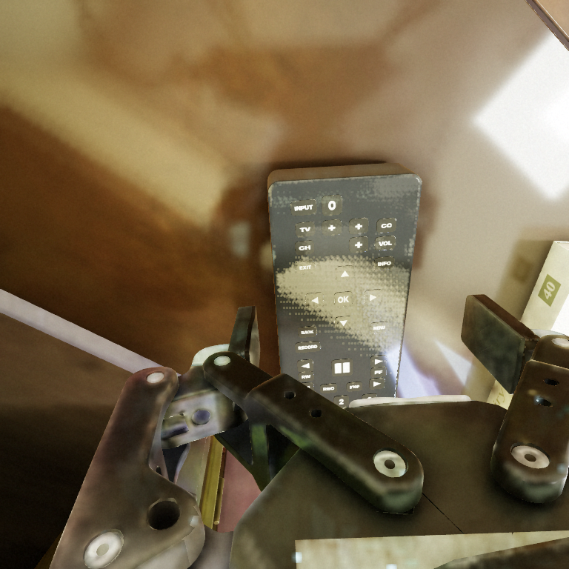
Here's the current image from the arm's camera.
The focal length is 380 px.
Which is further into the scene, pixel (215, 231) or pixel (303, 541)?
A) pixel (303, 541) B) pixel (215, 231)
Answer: B
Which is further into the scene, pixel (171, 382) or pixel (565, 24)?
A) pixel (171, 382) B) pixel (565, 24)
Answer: B
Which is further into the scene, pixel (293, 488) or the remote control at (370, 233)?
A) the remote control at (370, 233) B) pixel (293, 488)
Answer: A
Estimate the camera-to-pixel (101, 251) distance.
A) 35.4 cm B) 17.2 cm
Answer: B
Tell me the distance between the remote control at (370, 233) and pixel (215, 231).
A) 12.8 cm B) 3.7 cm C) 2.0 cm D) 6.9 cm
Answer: D
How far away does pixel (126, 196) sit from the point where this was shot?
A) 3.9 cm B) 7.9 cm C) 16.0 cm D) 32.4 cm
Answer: C
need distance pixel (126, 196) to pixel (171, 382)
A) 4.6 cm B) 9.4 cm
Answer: B
